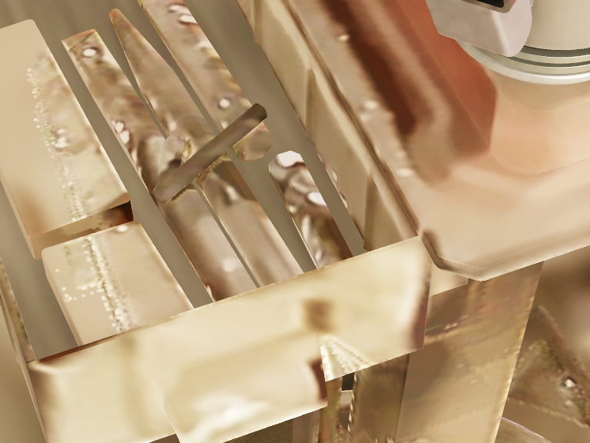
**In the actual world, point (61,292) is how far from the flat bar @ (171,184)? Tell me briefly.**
I get 2.3 inches.

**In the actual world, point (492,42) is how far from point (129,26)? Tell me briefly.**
I get 9.4 inches.

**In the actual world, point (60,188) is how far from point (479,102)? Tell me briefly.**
I get 6.6 inches.

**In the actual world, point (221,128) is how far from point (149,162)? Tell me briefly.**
I get 1.4 inches.

